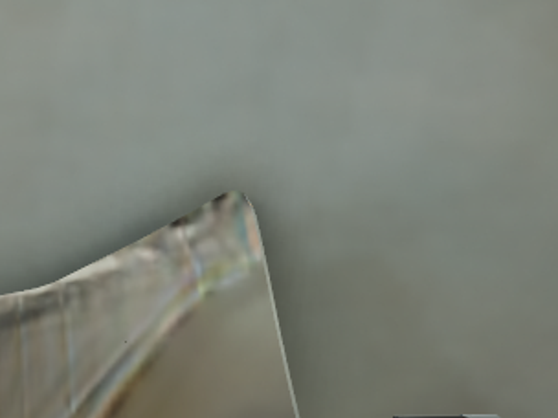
Q1. What's the range from the camera to the surface at (208, 406)? In centimetres, please.
A1. I'd estimate 11.5 centimetres.

Q2. Not the pixel distance, the real one: how far is the surface at (368, 59) from the surface at (325, 409)? In centimetres, please.
A2. That's roughly 8.4 centimetres.

Q3. Can you tell how far the surface at (325, 19) is from the camera? In centimetres, please.
A3. Around 11.6 centimetres.

